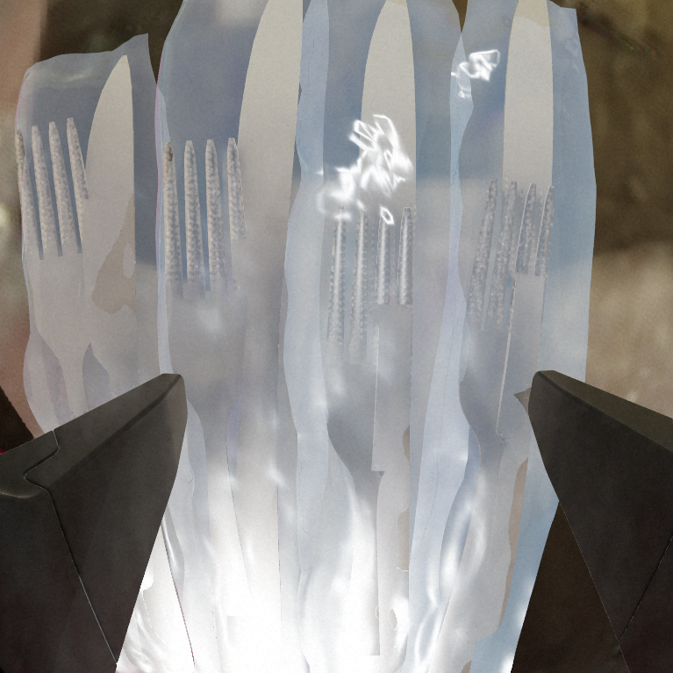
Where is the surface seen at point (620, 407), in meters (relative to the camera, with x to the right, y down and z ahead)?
(0.048, 0.013, 0.086)

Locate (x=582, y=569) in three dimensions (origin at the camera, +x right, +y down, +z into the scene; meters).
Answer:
(0.076, 0.075, 0.152)

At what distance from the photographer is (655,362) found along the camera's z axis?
14.5 cm

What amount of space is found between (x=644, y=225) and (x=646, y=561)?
0.104 m

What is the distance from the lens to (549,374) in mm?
106

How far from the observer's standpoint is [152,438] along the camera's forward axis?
0.293 ft

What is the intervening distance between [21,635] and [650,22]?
205 millimetres

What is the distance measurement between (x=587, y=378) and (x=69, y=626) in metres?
0.137

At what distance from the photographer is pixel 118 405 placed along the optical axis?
8.8 cm

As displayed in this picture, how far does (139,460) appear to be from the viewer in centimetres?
8.4

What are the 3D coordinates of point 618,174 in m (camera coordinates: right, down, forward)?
(0.081, -0.044, 0.138)

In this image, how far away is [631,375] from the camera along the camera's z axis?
14.5 cm

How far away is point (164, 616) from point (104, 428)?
0.091 m

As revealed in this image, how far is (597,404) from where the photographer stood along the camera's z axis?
0.288 ft

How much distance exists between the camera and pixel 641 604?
71 mm

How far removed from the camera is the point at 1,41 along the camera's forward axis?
126mm
